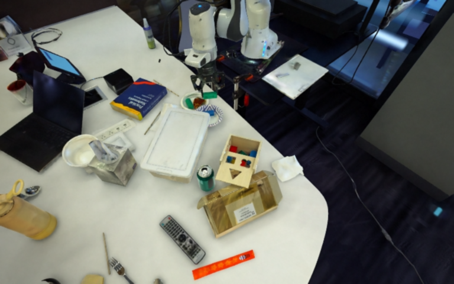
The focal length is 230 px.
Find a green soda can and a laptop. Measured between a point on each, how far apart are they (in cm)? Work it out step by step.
Green soda can: at (202, 173), depth ≈ 86.8 cm
Laptop: at (52, 99), depth ≈ 113.2 cm
Difference in the image plane ≈ 82.9 cm
Depth difference = 113.2 - 86.8 = 26.4 cm
Total distance = √(difference in the image plane² + depth difference²) = √(82.9² + 26.4²) = 87.0 cm
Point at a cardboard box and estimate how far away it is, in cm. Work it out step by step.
Location: (222, 207)
Edges: (207, 218), (278, 184)
Span in the image = √((278 - 207)² + (218 - 184)²) = 79 px
Real span ≈ 29.0 cm
Distance = focal length × real span / span in the image = 230 × 29.0 / 79 = 84.4 cm
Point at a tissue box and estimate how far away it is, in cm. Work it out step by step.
Location: (118, 171)
Edges: (92, 158), (134, 170)
Span in the image = √((134 - 92)² + (170 - 158)²) = 44 px
Real span ≈ 16.9 cm
Distance = focal length × real span / span in the image = 230 × 16.9 / 44 = 88.3 cm
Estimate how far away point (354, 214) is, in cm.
164.8
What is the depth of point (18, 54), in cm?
148.5
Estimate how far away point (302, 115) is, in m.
2.13
